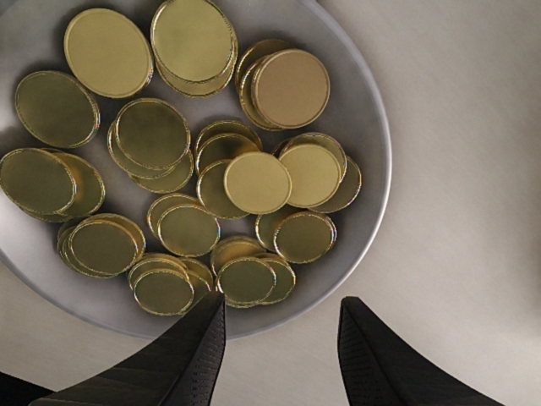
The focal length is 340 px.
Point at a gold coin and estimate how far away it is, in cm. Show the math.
Position in the image: (255, 183)
Edge pixels: (223, 182), (291, 182)
Span in the image = 291 - 223 = 68 px
Real span ~ 3.4 cm
Depth = focal length * real span / span in the image = 340 * 3.4 / 68 = 17.0 cm
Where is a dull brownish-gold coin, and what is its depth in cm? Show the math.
Position in the image: (283, 100)
Edge pixels: (292, 49), (292, 128)
Span in the image = 128 - 49 = 79 px
Real span ~ 3.4 cm
Depth = focal length * real span / span in the image = 340 * 3.4 / 79 = 14.6 cm
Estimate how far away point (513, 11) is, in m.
0.152
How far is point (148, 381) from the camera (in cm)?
6.7
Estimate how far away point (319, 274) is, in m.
0.202
